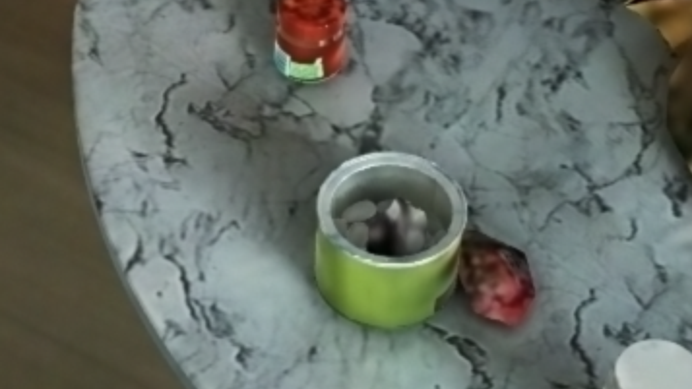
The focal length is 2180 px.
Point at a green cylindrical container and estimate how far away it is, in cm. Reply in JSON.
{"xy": [392, 277], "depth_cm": 123.3}
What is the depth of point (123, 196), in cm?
134.0
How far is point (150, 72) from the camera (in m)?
1.413
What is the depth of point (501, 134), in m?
1.375
